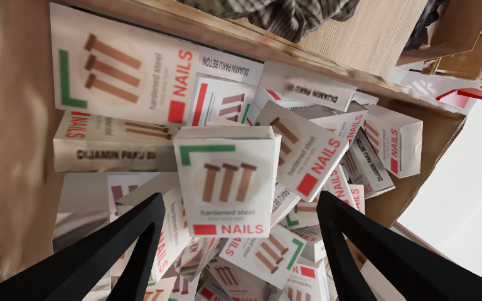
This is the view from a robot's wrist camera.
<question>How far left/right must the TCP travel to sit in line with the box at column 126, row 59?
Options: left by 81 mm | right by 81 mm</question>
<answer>left by 81 mm</answer>
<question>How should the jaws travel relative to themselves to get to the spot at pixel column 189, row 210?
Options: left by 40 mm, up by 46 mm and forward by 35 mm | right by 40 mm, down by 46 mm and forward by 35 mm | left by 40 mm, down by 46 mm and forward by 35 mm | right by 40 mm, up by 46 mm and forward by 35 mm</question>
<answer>left by 40 mm, down by 46 mm and forward by 35 mm</answer>
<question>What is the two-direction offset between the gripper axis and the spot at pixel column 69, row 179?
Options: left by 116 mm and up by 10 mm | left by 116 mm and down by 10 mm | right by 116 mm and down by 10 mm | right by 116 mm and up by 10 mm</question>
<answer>left by 116 mm and down by 10 mm</answer>
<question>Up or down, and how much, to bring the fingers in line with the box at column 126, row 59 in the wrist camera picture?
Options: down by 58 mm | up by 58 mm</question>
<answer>up by 58 mm</answer>
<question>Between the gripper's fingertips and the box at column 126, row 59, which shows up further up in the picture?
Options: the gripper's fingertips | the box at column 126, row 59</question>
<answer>the box at column 126, row 59</answer>
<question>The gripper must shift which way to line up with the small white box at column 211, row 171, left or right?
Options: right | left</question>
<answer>left</answer>
